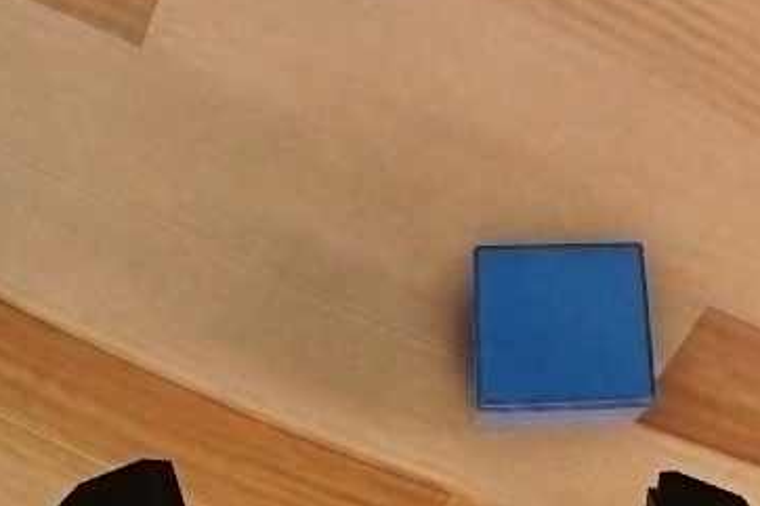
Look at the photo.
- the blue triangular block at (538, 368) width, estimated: 2.9cm
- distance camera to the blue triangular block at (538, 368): 12.8cm
